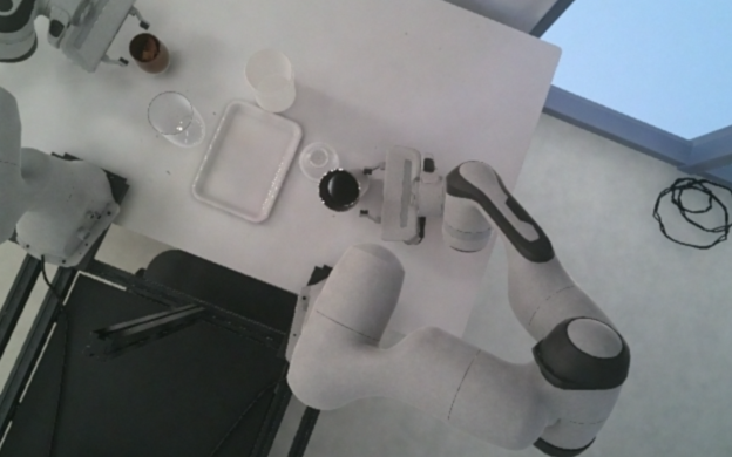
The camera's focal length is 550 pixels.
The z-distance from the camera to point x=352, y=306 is 0.778 metres.
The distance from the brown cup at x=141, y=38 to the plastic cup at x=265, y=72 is 0.266 metres.
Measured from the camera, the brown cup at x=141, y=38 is 1.151 metres away.
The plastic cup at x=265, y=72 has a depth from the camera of 1.201 metres.
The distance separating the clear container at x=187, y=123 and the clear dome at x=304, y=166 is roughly 0.280 metres.
